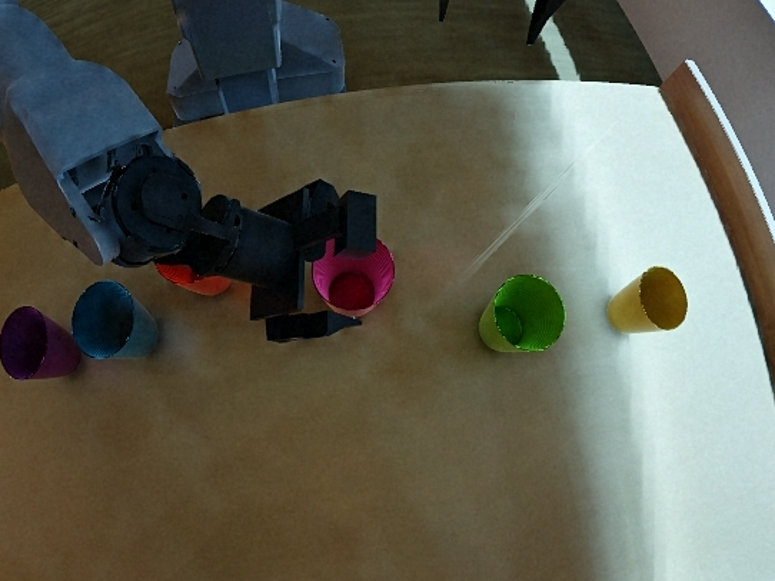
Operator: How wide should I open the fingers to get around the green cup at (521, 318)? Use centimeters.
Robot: 8
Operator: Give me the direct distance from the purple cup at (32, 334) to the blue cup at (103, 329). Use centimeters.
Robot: 11
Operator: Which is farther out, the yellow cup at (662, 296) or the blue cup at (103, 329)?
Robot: yellow cup
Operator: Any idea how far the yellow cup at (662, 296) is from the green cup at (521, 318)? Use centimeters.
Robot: 19
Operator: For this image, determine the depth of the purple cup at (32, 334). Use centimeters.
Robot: 35
